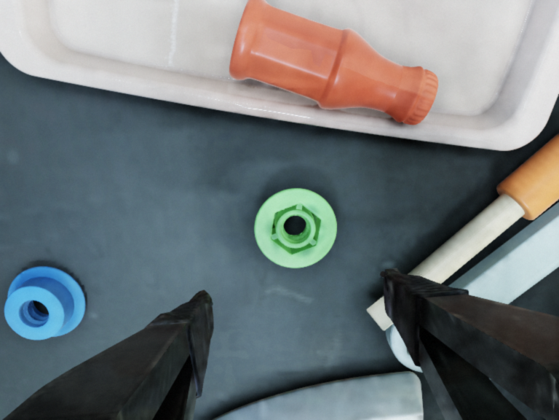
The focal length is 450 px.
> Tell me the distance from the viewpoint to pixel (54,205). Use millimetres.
It's about 193 millimetres away.
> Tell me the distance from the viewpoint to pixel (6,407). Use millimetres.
It's about 216 millimetres away.
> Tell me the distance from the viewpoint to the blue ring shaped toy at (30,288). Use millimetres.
It's about 187 millimetres away.
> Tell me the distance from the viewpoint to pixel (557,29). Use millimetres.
It's about 170 millimetres away.
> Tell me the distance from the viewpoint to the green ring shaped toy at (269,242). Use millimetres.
It's about 185 millimetres away.
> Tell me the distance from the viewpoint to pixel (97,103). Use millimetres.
It's about 184 millimetres away.
